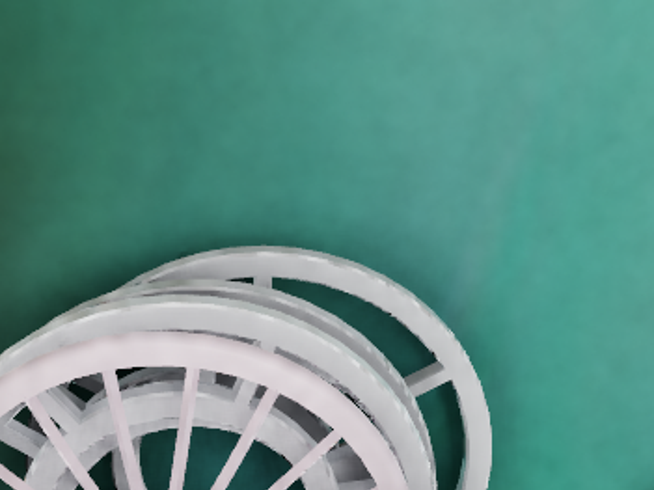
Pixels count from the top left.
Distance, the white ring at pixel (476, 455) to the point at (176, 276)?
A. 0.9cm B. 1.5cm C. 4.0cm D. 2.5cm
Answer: C.
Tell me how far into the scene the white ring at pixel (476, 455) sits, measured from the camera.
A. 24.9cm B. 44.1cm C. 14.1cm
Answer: C.
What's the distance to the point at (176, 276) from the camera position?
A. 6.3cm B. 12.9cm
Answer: B.
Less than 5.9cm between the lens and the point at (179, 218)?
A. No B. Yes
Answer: A.
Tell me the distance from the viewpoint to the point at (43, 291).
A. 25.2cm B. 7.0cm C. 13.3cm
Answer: C.
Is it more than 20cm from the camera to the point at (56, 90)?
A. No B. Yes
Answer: A.
